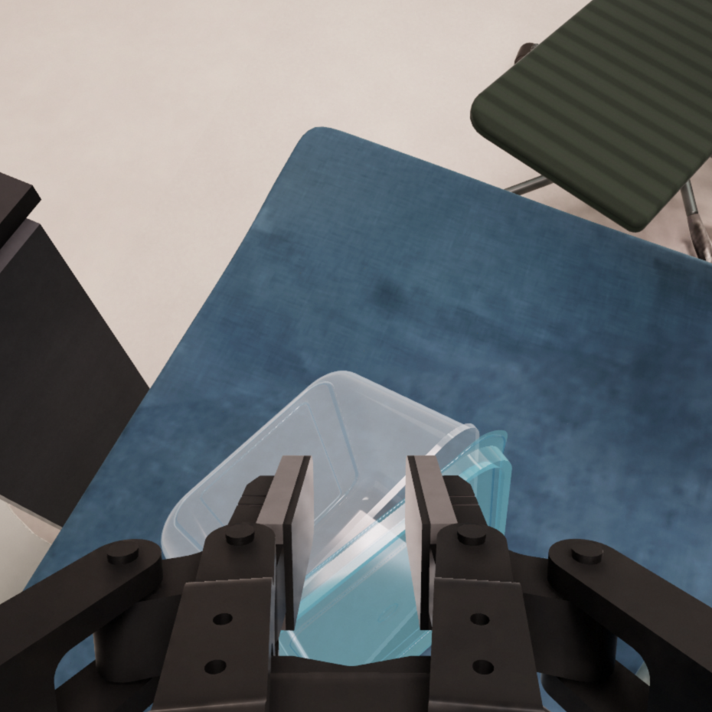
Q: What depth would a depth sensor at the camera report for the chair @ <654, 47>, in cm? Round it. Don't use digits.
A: Eighty-six centimetres.
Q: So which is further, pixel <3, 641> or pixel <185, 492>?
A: Pixel <185, 492>.
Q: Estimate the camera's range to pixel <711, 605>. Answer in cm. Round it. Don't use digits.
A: Thirty-two centimetres.
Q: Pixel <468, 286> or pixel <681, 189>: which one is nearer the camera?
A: Pixel <468, 286>.
